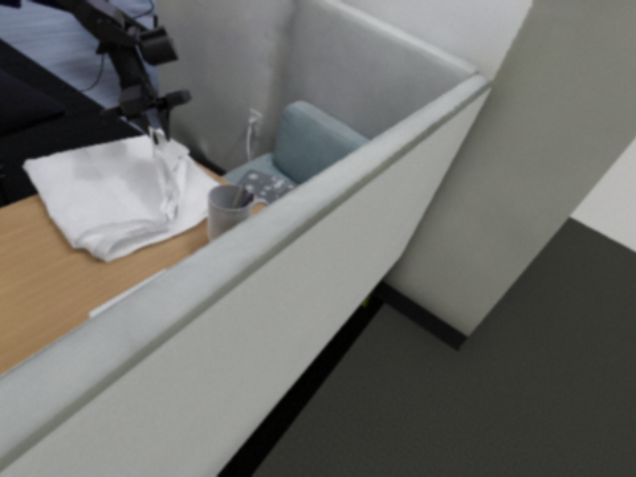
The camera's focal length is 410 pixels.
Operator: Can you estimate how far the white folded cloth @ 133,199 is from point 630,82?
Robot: 127.4 centimetres
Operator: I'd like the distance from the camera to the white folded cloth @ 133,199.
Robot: 95.1 centimetres
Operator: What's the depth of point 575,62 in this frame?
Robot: 106.5 centimetres
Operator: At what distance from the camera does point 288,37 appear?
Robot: 153.9 centimetres
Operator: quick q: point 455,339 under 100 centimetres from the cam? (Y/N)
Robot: N
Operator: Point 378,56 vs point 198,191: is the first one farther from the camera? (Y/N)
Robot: Y
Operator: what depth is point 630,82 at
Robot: 101.7 centimetres
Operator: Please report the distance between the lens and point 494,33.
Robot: 114.2 centimetres
